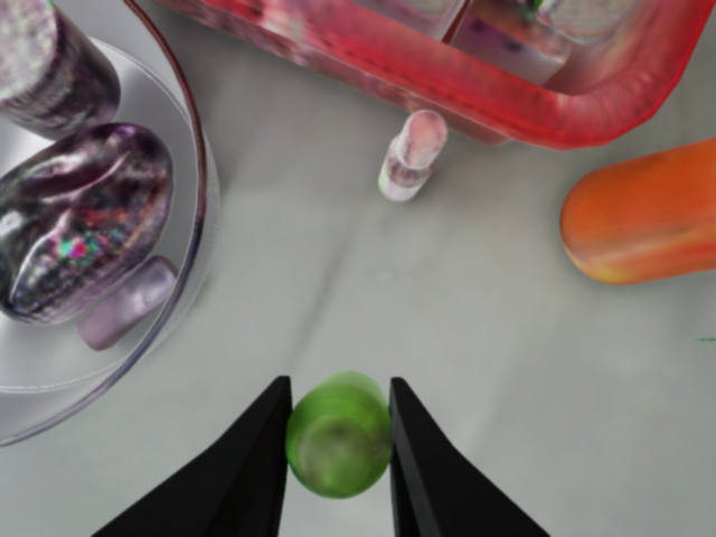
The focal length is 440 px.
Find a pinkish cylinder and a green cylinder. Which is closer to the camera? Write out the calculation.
Pinkish cylinder: at (118, 304), depth ~ 19.8 cm
Green cylinder: at (354, 454), depth ~ 9.6 cm
Comparison: 9.6 < 19.8
Answer: green cylinder
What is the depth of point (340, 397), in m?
0.101
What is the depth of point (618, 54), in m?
0.158
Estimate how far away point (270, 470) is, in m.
0.096
